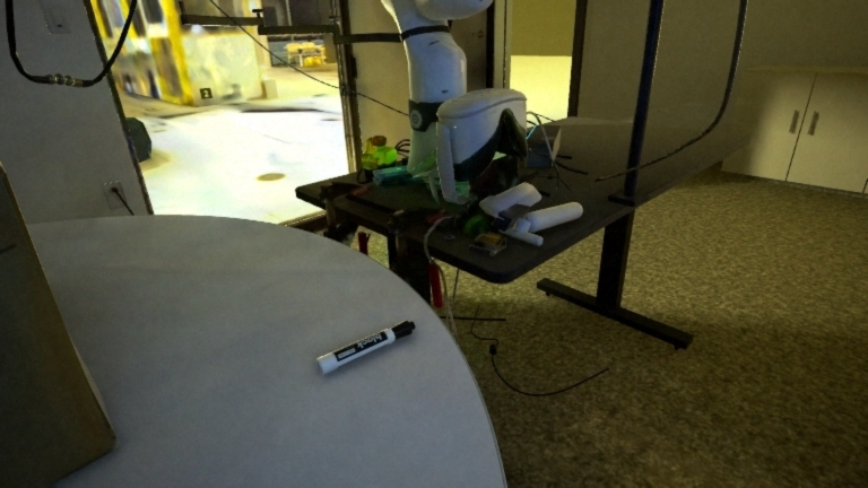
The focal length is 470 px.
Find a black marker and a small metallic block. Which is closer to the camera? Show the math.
Black marker: at (365, 348), depth ≈ 52.0 cm
Small metallic block: at (484, 245), depth ≈ 72.5 cm
Compare the depths: 52.0 < 72.5
Closer: black marker
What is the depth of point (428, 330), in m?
0.569
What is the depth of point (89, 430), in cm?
39.9
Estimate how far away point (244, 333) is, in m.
0.577
